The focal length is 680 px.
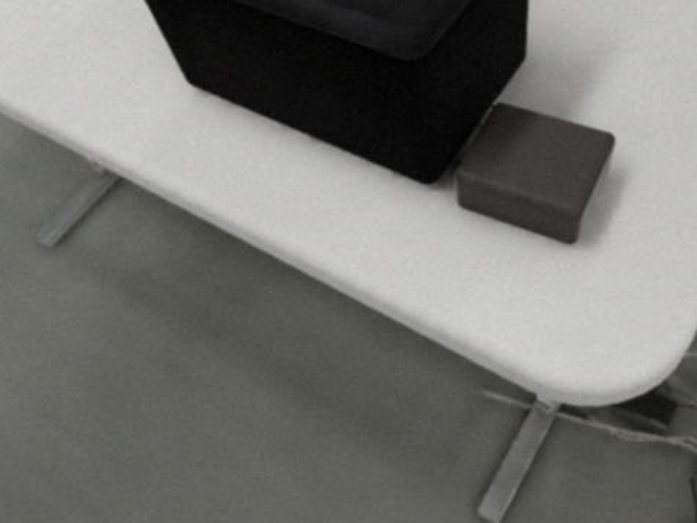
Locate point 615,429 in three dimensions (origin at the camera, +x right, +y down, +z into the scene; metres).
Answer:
(0.385, 0.242, 0.960)

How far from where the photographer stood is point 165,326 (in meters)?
1.214

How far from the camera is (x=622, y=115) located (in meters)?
0.337

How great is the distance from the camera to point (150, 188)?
391 millimetres

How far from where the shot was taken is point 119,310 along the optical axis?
124.9 cm

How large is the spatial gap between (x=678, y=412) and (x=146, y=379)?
0.845 m

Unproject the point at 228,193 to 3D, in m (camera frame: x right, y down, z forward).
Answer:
(-0.062, -0.036, 0.358)

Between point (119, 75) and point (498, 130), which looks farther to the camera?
point (119, 75)

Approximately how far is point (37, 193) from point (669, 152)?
1374 mm

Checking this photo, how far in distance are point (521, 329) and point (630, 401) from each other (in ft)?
2.540

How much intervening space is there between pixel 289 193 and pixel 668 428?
83.4cm

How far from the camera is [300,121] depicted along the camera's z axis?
0.354m

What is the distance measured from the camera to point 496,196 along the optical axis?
0.299 m

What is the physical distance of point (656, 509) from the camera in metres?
0.913

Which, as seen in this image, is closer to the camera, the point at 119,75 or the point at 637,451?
the point at 119,75

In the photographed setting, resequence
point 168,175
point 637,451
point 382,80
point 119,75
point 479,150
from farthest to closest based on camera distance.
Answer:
1. point 637,451
2. point 119,75
3. point 168,175
4. point 479,150
5. point 382,80

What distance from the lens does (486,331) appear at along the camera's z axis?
291mm

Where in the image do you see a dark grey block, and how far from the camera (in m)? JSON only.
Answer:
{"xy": [526, 190], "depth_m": 0.291}
